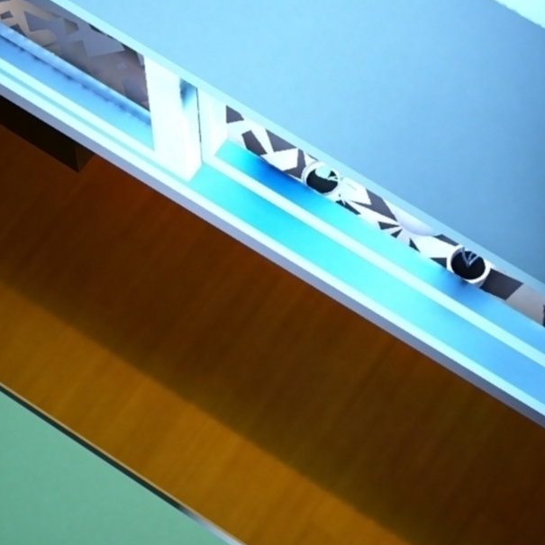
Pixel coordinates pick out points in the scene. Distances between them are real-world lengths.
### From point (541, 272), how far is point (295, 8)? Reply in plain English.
Roughly 0.27 m.

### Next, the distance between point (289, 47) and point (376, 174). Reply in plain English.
It comes to 0.12 m.

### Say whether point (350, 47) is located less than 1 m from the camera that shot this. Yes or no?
no

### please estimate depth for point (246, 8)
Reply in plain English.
Close to 1.30 m.

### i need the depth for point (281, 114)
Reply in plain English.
Point (281, 114) sits about 1.26 m away.

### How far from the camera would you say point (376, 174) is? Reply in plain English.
Looks like 1.25 m.

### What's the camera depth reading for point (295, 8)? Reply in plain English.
It's about 1.30 m away.

